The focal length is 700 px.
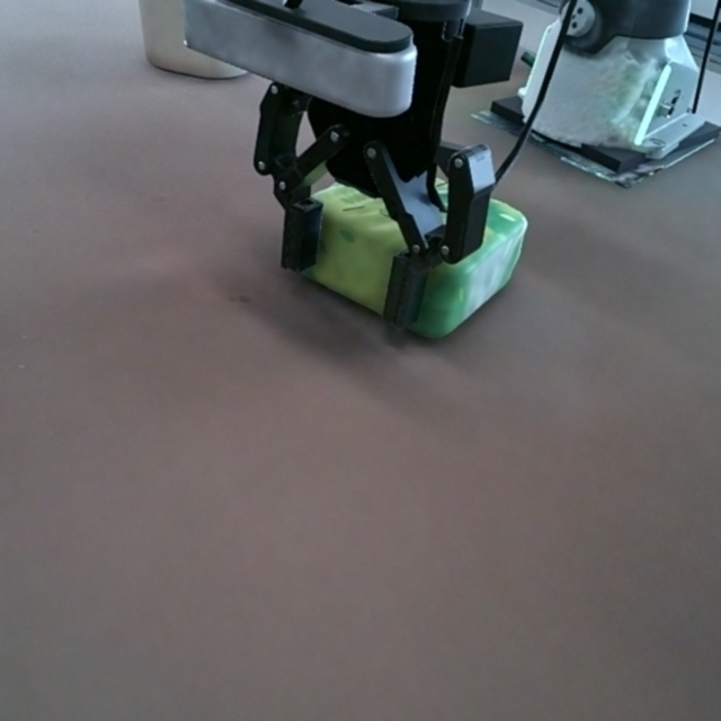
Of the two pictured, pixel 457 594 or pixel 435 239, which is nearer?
pixel 457 594

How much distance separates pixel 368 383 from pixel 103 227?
0.25 m

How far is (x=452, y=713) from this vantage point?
27.6 cm

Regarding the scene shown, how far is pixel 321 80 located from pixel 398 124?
0.09m

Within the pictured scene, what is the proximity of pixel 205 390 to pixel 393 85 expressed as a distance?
0.20 meters

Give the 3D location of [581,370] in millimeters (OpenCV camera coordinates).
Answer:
(142, 6, 453)

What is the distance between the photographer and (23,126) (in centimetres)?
63.4

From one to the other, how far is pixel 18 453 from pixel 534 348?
31.2 cm

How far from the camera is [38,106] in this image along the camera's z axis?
672 millimetres

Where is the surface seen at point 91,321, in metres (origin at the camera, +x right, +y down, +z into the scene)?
(-0.166, -0.024, 0.435)

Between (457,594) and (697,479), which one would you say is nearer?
(457,594)

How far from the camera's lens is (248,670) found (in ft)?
0.92

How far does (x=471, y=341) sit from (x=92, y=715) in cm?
30.2

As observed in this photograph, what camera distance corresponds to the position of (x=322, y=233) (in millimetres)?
470

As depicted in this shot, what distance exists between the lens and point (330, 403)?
403mm

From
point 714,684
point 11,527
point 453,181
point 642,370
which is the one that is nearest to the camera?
point 714,684

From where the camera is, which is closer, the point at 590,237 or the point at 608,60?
the point at 590,237

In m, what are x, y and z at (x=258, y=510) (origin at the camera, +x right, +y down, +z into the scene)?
(-0.049, 0.073, 0.340)

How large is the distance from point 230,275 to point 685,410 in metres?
0.31

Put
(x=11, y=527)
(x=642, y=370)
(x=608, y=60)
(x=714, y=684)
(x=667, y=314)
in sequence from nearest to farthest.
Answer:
(x=714, y=684) < (x=11, y=527) < (x=642, y=370) < (x=667, y=314) < (x=608, y=60)

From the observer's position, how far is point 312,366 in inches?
16.77

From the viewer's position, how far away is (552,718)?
27.9cm

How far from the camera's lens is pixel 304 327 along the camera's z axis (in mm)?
455
